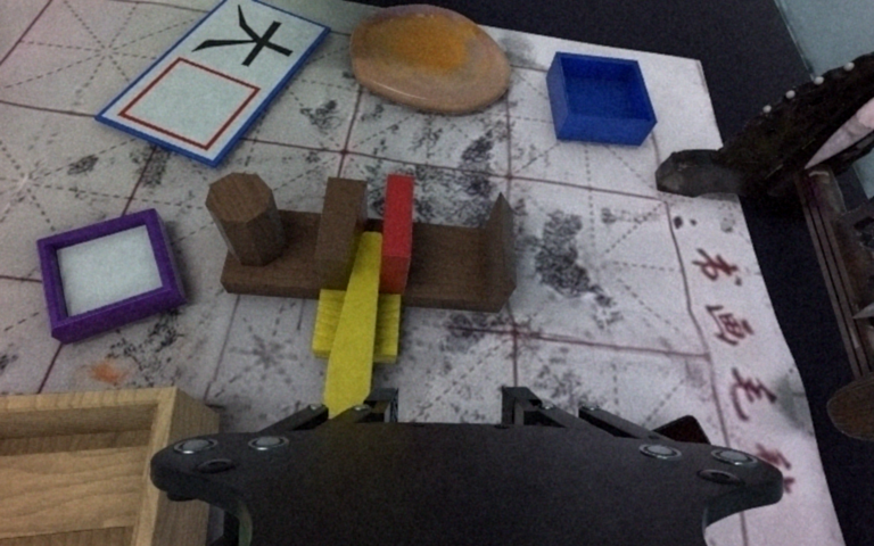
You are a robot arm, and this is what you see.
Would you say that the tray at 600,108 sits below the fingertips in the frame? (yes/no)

No

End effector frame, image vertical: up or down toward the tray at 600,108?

Up

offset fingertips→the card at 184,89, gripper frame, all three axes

15.2 cm to the left, 15.7 cm up and 12.5 cm forward

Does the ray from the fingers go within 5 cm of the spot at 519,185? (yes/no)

No

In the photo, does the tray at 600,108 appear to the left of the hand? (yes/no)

No

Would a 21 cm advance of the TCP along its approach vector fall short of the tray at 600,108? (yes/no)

No

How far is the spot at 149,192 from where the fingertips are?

~20.4 cm

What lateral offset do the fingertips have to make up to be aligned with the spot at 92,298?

15.5 cm to the left

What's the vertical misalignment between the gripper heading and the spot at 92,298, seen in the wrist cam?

3.5 cm up

